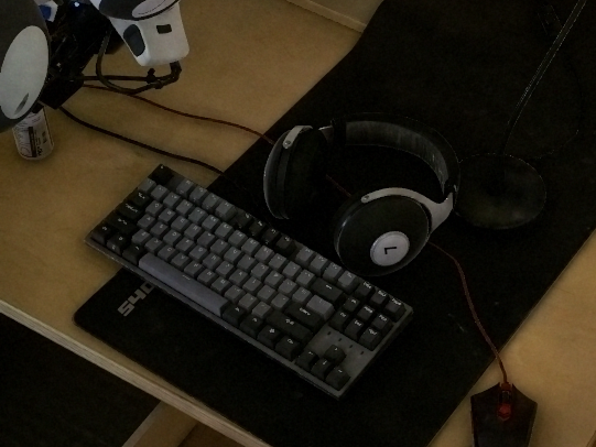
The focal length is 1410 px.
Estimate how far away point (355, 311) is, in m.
1.492
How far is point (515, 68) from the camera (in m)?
1.768
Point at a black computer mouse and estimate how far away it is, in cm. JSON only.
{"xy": [499, 426], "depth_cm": 139.7}
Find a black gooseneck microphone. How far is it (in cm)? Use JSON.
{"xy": [502, 182], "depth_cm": 161.2}
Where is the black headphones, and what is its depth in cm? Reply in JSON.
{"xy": [398, 229], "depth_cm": 151.6}
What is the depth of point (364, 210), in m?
1.508
